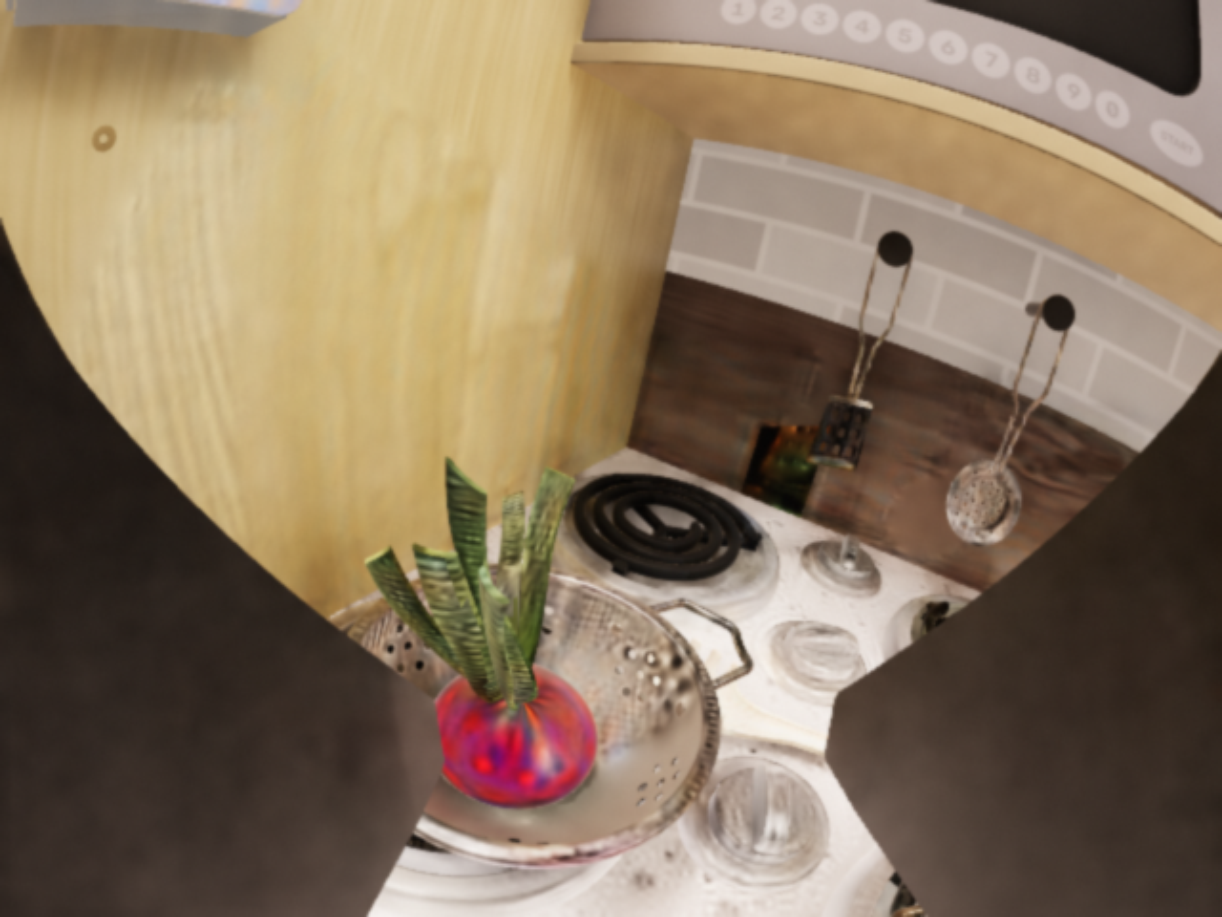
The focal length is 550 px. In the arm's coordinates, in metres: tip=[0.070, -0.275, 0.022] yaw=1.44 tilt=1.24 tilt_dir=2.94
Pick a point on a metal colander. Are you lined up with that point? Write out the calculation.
Metal colander: at (579, 830)
Spot straight below the gripper: (587, 858)
Offset right in the image ≈ 0.002 m
Offset up in the image ≈ 0.017 m
Image right, in the arm's axes = (cos(yaw), sin(yaw)) = (cos(1.44), sin(1.44)) = (0.130, 0.991)
Image up, in the arm's axes = (-sin(yaw), cos(yaw)) = (-0.991, 0.130)
Move = offset right · image right + offset up · image up = 0.002 · (0.130, 0.991) + 0.017 · (-0.991, 0.130) = (-0.017, 0.004) m
New position = tip + move = (0.070, -0.275) + (-0.017, 0.004) = (0.053, -0.271) m
Distance to move = √((-0.017)² + 0.004²) = 0.017 m
Lined up (within 0.02 m)? 0.017 < 0.02, so yes
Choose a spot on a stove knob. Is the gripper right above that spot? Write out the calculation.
Stove knob: at (825, 644)
Spot straight below the gripper: (587, 858)
Offset right in the image ≈ 0.109 m
Offset up in the image ≈ 0.119 m
Image right, in the arm's axes = (cos(yaw), sin(yaw)) = (cos(1.44), sin(1.44)) = (0.130, 0.991)
Image up, in the arm's axes = (-sin(yaw), cos(yaw)) = (-0.991, 0.130)
Move = offset right · image right + offset up · image up = 0.109 · (0.130, 0.991) + 0.119 · (-0.991, 0.130) = (-0.104, 0.123) m
New position = tip + move = (0.070, -0.275) + (-0.104, 0.123) = (-0.034, -0.152) m
Distance to move = √((-0.104)² + 0.123²) = 0.161 m
Lined up (within 0.02 m)? 0.161 ≥ 0.02, so no
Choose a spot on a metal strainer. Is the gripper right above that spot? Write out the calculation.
Metal strainer: at (1012, 486)
Spot straight below the gripper: (587, 858)
Offset right in the image ≈ 0.223 m
Offset up in the image ≈ 0.169 m
Image right, in the arm's axes = (cos(yaw), sin(yaw)) = (cos(1.44), sin(1.44)) = (0.130, 0.991)
Image up, in the arm's axes = (-sin(yaw), cos(yaw)) = (-0.991, 0.130)
Move = offset right · image right + offset up · image up = 0.223 · (0.130, 0.991) + 0.169 · (-0.991, 0.130) = (-0.138, 0.243) m
New position = tip + move = (0.070, -0.275) + (-0.138, 0.243) = (-0.068, -0.032) m
Distance to move = √((-0.138)² + 0.243²) = 0.279 m
Lined up (within 0.02 m)? 0.279 ≥ 0.02, so no
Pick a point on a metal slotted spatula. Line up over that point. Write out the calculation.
Metal slotted spatula: at (825, 461)
Spot straight below the gripper: (587, 858)
Offset right in the image ≈ 0.127 m
Offset up in the image ≈ 0.219 m
Image right, in the arm's axes = (cos(yaw), sin(yaw)) = (cos(1.44), sin(1.44)) = (0.130, 0.991)
Image up, in the arm's axes = (-sin(yaw), cos(yaw)) = (-0.991, 0.130)
Move = offset right · image right + offset up · image up = 0.127 · (0.130, 0.991) + 0.219 · (-0.991, 0.130) = (-0.201, 0.154) m
New position = tip + move = (0.070, -0.275) + (-0.201, 0.154) = (-0.131, -0.121) m
Distance to move = √((-0.201)² + 0.154²) = 0.253 m
Lined up before moving (within 0.02 m)? 0.253 ≥ 0.02, so no
